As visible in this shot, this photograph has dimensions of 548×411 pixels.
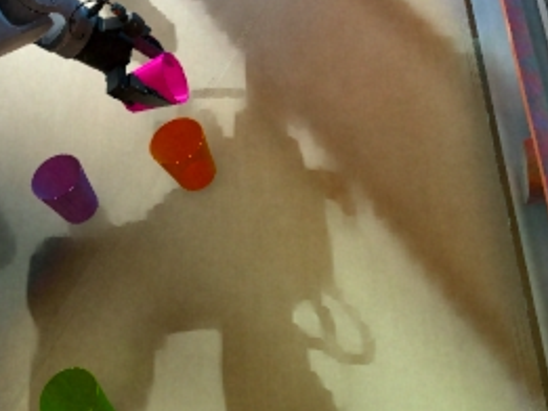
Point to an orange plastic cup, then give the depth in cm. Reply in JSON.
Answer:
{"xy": [175, 143], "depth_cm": 145.8}

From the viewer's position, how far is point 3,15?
131.6 centimetres

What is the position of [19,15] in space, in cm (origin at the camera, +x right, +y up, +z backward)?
(-32.7, 24.5, -134.9)

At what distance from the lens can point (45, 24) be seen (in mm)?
1358

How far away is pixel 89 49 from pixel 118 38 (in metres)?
0.05

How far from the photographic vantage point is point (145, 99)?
1468mm

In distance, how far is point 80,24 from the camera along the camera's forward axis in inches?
54.80

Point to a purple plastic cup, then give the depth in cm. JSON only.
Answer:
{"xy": [55, 177], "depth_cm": 148.5}

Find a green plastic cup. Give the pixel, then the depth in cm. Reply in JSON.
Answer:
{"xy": [78, 399], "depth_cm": 130.0}

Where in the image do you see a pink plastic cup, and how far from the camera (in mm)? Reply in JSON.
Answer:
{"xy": [160, 76], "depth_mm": 1482}

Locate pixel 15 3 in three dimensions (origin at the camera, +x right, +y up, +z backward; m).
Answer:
(-0.329, 0.259, -1.336)

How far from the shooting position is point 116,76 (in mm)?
1432

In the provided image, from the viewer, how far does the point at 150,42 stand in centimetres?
153.0

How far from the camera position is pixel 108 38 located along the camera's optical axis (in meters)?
1.42

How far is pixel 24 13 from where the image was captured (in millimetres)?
1346
